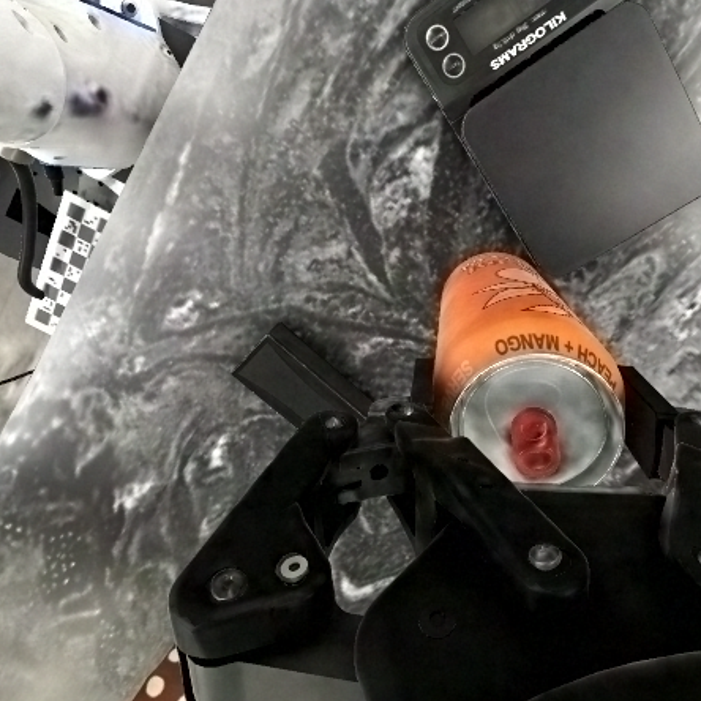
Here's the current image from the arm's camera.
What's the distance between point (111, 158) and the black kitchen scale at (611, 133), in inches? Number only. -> 18.1
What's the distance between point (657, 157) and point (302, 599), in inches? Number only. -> 11.8
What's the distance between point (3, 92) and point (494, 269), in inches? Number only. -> 13.4
